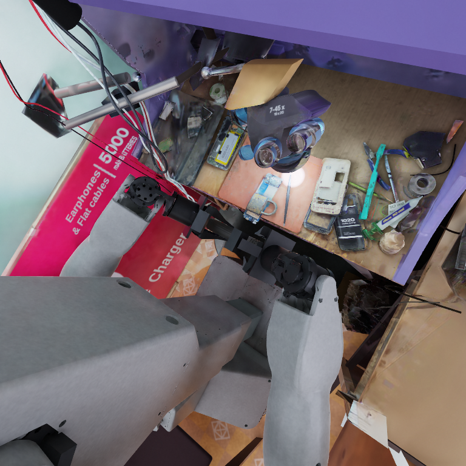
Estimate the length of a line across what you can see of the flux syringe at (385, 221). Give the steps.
Actual size ≈ 12.4 cm
Edge pixels: (367, 237), (412, 199)
Size in pixels = √((412 − 367)² + (237 − 199)²) = 59 px
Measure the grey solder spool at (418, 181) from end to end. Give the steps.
Actual size ≈ 4.8 cm
Edge pixels: (413, 176), (429, 192)
Size in pixels = √((429 − 413)² + (192 − 176)²) = 23 px
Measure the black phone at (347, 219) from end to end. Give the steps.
Actual size ≈ 11.9 cm
Edge pixels: (344, 200), (353, 249)
Size in pixels = √((353 − 344)² + (249 − 200)²) = 50 px
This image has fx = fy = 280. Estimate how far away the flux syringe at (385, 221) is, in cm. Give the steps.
Depth = focal length × actual size / size in pixels = 280 × 12.4 / 59 = 58.8 cm
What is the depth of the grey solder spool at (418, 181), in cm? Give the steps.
Depth = focal length × actual size / size in pixels = 280 × 4.8 / 23 = 58.4 cm
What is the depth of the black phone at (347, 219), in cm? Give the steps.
Depth = focal length × actual size / size in pixels = 280 × 11.9 / 50 = 66.6 cm
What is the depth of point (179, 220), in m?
0.626
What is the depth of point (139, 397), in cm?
41.5
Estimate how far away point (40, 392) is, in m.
0.239
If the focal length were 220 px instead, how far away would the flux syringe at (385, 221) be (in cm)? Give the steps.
Depth = focal length × actual size / size in pixels = 220 × 12.4 / 59 = 46.2 cm
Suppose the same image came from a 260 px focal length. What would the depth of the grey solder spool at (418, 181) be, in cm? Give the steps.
Depth = focal length × actual size / size in pixels = 260 × 4.8 / 23 = 54.3 cm
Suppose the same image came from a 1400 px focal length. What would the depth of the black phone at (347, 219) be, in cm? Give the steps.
Depth = focal length × actual size / size in pixels = 1400 × 11.9 / 50 = 333.2 cm
